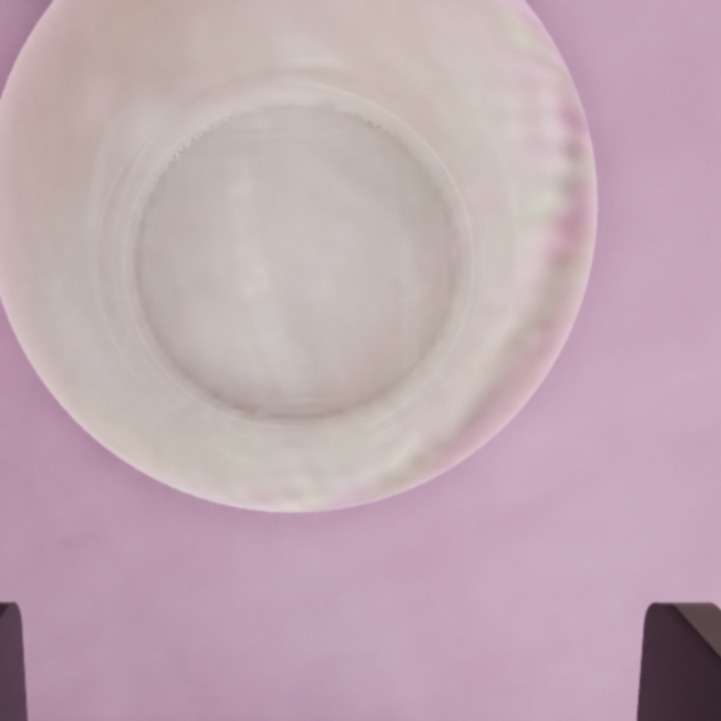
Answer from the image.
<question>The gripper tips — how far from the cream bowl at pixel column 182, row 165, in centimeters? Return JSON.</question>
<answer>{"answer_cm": 7.3}</answer>
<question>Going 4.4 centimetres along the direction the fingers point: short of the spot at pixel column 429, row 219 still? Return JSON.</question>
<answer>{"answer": false}</answer>
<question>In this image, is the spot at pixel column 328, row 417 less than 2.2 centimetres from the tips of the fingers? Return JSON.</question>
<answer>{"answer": false}</answer>
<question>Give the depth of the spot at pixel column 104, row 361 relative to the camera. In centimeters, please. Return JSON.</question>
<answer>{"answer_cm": 15.3}</answer>
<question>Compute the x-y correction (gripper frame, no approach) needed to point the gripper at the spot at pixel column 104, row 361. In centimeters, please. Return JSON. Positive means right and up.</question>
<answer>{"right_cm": -3.5, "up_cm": 3.2}</answer>
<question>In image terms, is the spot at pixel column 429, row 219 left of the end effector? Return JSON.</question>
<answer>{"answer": false}</answer>
